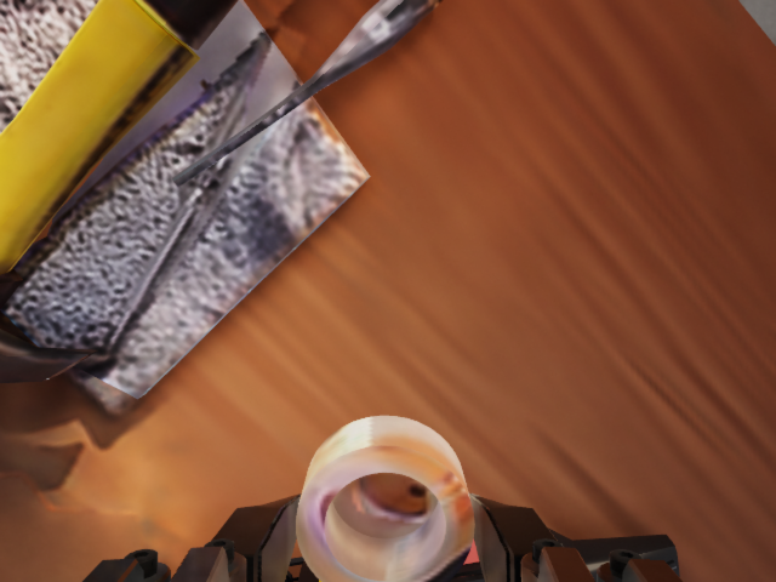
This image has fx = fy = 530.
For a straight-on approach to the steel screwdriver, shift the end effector 0.2cm to the left and 15.6cm up.
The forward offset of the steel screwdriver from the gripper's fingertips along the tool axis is 1.4cm.
